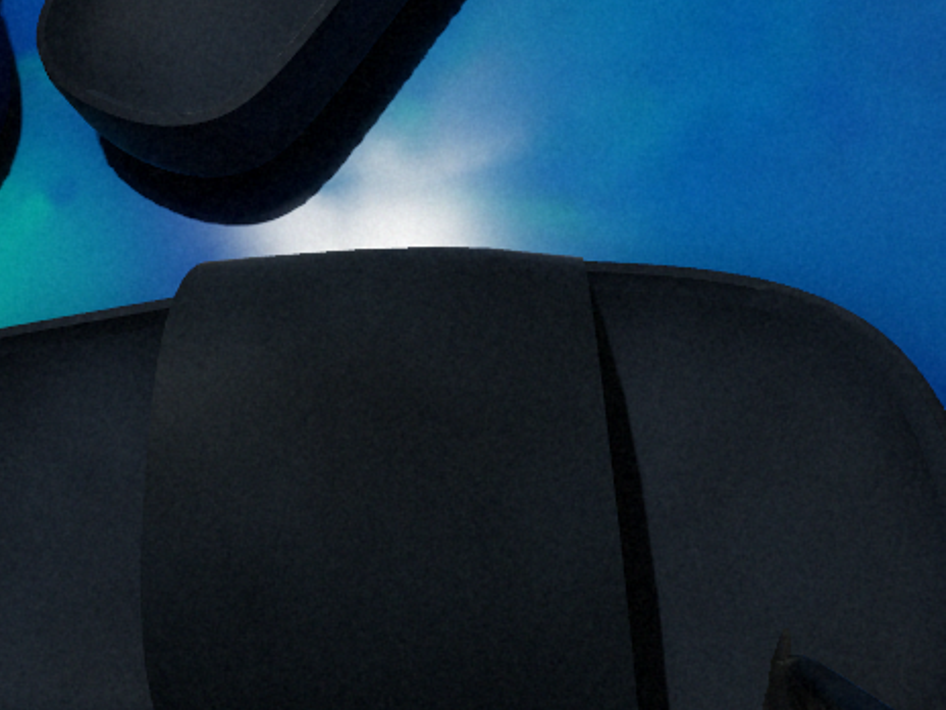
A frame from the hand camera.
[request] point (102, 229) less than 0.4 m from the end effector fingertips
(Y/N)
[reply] Y
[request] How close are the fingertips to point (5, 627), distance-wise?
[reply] 0.099 m
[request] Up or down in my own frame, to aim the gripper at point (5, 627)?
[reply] down
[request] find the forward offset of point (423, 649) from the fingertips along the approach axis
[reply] 0.019 m
